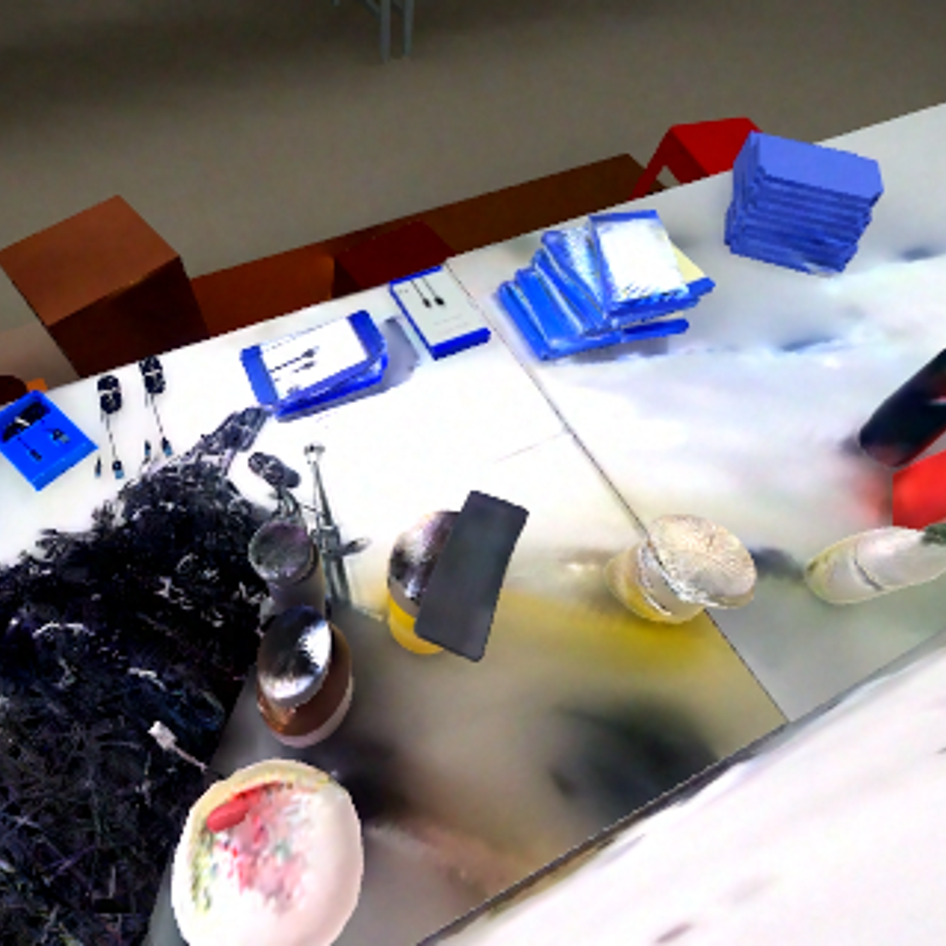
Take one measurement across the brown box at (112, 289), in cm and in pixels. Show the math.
Real size ~ 33.1 cm
Opposite edges: (41, 323), (180, 258)
Size in pixels = sqrt((180 - 41)**2 + (323 - 258)**2) = 153 px
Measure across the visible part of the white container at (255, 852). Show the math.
Real size ~ 16.1 cm
Opposite edges: (178, 852), (363, 852)
Size in pixels = 363 - 178 = 185 px
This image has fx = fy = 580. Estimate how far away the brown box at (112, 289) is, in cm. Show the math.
Depth = focal length * real size / size in pixels = 580 * 33.1 / 153 = 125.5 cm
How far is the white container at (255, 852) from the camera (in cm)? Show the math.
Depth = focal length * real size / size in pixels = 580 * 16.1 / 185 = 50.5 cm
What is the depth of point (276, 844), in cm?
47.2
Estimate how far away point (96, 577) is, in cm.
69.6
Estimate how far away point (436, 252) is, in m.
1.54
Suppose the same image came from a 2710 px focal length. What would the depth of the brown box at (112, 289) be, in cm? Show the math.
Depth = focal length * real size / size in pixels = 2710 * 33.1 / 153 = 586.3 cm
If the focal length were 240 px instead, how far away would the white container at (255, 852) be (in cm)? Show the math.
Depth = focal length * real size / size in pixels = 240 * 16.1 / 185 = 20.9 cm
